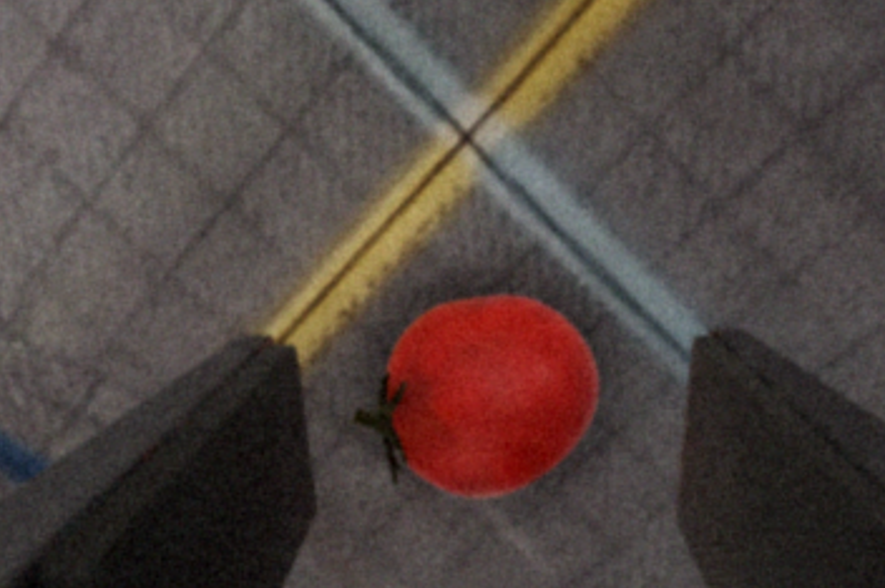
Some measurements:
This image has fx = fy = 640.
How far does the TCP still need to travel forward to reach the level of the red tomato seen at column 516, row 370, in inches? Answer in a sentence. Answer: Only counting the approach direction, the red tomato seen at column 516, row 370 is forward of the fingertip plane by 0.3 in.
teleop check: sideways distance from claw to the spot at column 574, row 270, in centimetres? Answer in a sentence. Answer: The side-to-side move that centers the gripper on the spot at column 574, row 270 is 1.4 cm to the right.
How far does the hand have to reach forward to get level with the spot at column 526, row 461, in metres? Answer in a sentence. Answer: In the gripper's forward direction, the gap from the tips to the spot at column 526, row 461 measures 0.007 m.
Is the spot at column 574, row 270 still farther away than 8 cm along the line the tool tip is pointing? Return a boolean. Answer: false
